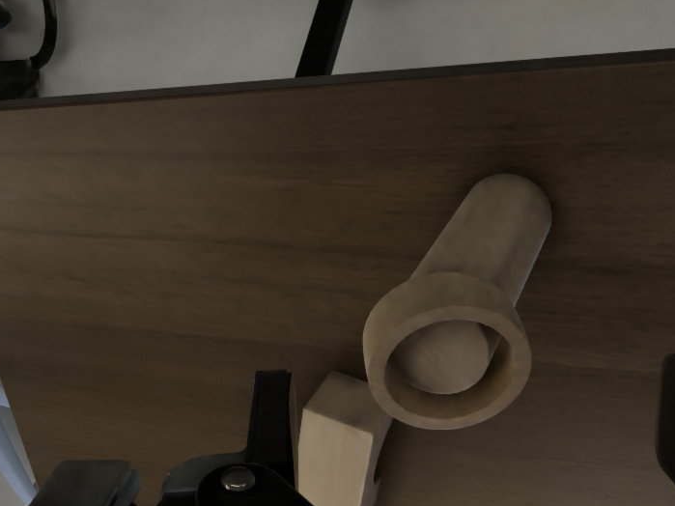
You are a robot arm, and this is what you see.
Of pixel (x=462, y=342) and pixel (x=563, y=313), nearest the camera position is pixel (x=462, y=342).
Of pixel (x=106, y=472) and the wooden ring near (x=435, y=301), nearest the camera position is pixel (x=106, y=472).
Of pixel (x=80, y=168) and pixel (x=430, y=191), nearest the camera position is pixel (x=430, y=191).
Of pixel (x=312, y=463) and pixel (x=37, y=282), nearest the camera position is pixel (x=312, y=463).
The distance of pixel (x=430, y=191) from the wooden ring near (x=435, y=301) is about 104 millimeters.
